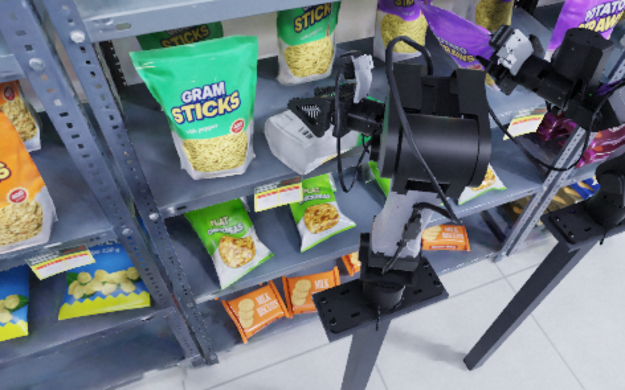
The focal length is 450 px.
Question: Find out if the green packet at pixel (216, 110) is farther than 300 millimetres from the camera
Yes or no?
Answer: Yes

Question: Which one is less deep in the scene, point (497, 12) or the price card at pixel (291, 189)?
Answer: The price card at pixel (291, 189)

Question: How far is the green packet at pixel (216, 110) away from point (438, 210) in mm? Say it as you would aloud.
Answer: Four hundred seventy-seven millimetres

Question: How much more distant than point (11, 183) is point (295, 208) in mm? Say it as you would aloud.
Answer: Five hundred thirty millimetres

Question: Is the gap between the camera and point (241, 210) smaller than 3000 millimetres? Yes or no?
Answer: Yes

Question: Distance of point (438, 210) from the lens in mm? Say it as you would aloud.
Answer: Four hundred twenty-one millimetres

